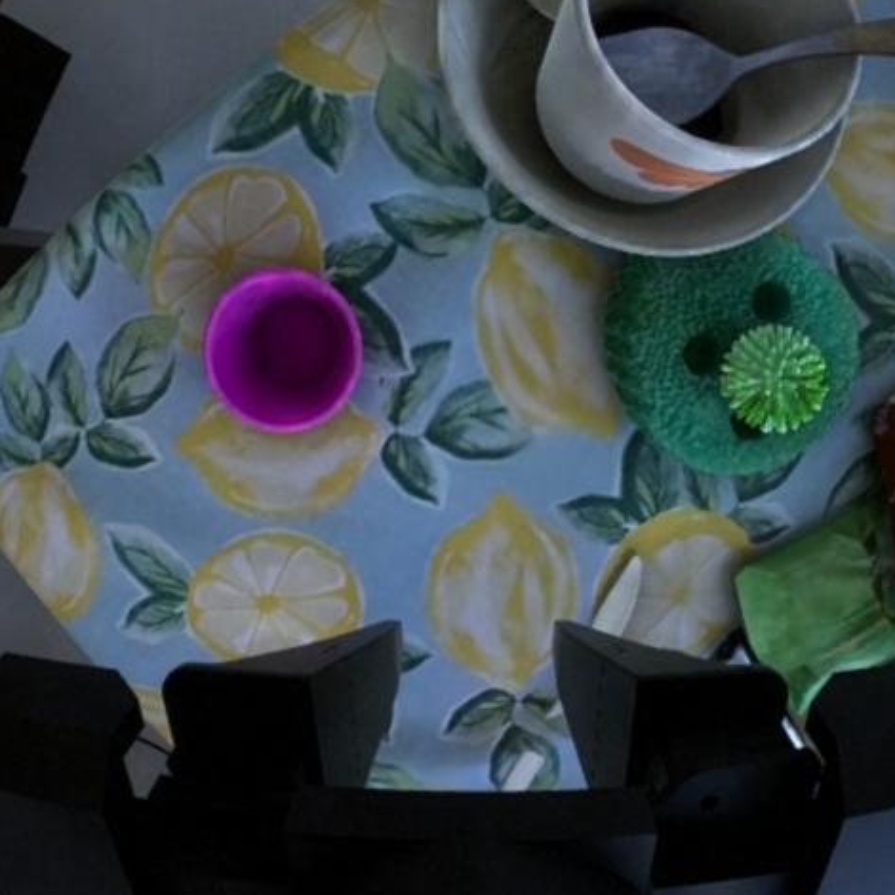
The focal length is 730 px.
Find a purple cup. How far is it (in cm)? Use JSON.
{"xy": [252, 334], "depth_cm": 28.0}
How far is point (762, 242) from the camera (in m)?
0.253
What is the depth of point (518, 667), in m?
0.315
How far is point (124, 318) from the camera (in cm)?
28.0
